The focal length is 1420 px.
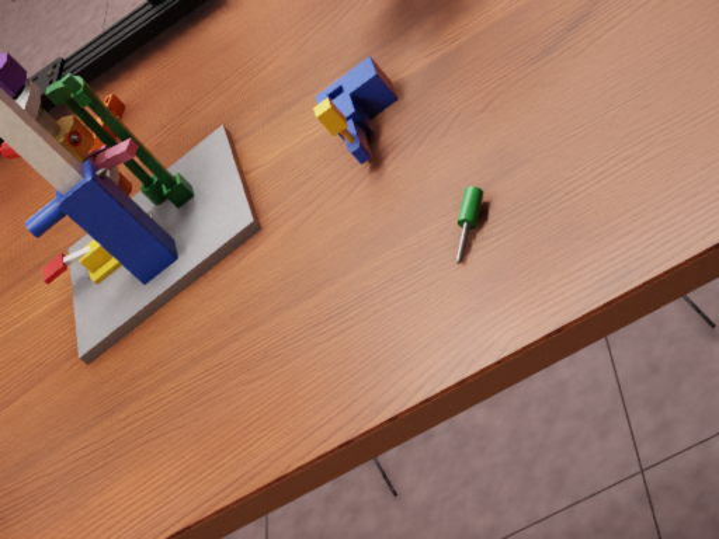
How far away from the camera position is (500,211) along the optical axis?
3.384 ft

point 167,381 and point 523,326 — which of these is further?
point 167,381

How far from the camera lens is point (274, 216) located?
1226mm

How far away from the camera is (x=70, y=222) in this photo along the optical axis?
1.477m

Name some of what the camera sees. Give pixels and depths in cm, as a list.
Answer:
- long grey beam [52, 157]: 119.0 cm
- green fork [72, 96]: 123.2 cm

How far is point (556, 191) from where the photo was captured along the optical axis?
1006 millimetres

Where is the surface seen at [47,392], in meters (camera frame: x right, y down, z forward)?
(-0.280, 0.110, 1.275)

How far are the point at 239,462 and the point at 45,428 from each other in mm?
275

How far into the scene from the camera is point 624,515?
1.763 metres

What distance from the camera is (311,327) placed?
1.085 m

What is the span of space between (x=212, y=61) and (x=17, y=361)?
1.282 ft

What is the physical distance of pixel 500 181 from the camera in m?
1.055

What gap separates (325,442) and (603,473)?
0.919m

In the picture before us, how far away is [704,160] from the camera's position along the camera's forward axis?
930 millimetres

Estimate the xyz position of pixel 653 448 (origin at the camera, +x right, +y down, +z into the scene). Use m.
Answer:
(0.372, 0.227, 1.803)

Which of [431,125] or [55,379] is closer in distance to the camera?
[431,125]

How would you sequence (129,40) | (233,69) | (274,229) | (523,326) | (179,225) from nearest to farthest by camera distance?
(523,326) < (274,229) < (179,225) < (233,69) < (129,40)

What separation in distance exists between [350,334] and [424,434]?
1.063 meters
